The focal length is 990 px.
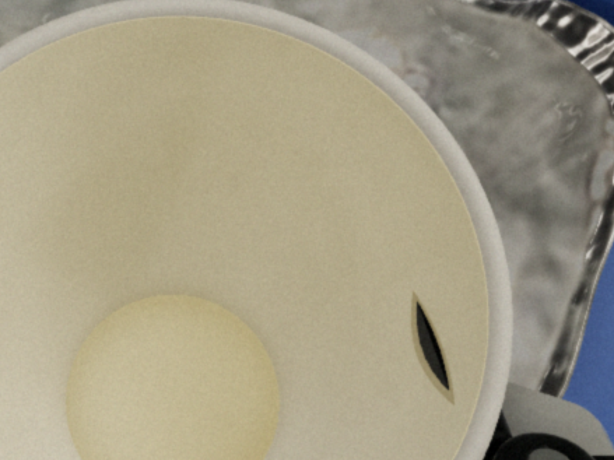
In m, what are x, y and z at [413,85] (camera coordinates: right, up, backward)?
(0.026, 0.036, -0.249)

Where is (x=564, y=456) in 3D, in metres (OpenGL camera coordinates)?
(0.028, -0.025, -0.117)

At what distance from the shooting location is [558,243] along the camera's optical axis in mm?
223

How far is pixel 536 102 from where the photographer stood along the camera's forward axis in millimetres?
235

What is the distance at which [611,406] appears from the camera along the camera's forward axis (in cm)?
24.5

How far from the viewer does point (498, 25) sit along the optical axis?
23.1 cm

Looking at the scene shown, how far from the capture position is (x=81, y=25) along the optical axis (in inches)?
4.93

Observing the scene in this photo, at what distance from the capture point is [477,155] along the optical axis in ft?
0.816

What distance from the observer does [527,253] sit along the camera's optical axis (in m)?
0.229

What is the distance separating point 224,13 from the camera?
12.8 centimetres

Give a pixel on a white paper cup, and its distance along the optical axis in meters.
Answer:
(196, 294), 0.221 meters
